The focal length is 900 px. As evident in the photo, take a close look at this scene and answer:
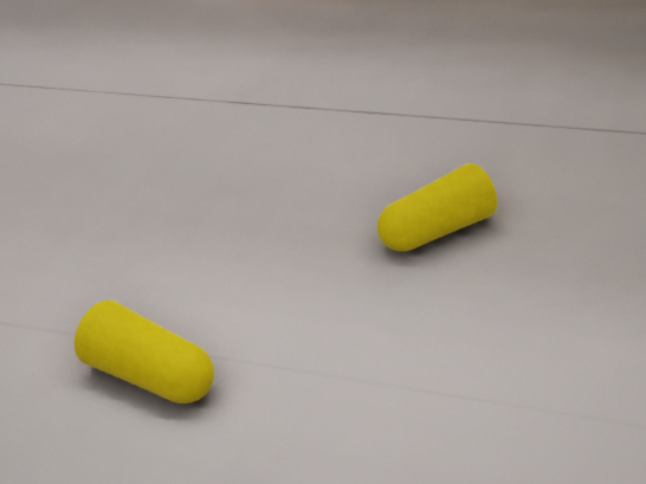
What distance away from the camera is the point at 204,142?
217 mm

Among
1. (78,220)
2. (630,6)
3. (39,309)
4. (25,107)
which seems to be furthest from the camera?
(630,6)

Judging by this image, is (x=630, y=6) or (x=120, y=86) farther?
(x=630, y=6)

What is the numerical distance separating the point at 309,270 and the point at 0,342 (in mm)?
58

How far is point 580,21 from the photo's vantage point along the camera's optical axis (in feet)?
0.853

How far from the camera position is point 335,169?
203 millimetres

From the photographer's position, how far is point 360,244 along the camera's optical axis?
7.03 inches

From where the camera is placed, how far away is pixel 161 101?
0.779 ft

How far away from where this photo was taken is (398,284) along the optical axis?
0.167 metres

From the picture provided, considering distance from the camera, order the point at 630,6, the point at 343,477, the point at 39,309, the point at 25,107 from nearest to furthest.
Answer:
the point at 343,477
the point at 39,309
the point at 25,107
the point at 630,6

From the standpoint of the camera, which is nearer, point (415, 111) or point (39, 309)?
point (39, 309)

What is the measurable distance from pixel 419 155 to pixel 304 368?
7.2 centimetres

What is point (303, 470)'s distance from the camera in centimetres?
13.3

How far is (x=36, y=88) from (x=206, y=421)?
5.61 inches

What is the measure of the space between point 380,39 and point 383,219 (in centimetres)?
10.4

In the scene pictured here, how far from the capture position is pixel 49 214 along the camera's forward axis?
0.643 feet

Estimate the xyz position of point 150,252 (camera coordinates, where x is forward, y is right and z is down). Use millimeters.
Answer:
(181, -35, 2)

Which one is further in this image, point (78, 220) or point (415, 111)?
point (415, 111)

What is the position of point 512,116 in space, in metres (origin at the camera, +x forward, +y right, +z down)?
(0.217, 0.046, -0.030)

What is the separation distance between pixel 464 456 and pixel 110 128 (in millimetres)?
134

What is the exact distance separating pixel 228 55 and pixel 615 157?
0.115 meters

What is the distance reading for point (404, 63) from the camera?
9.68 inches

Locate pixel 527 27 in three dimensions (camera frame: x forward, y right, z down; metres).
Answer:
(0.259, 0.059, -0.062)
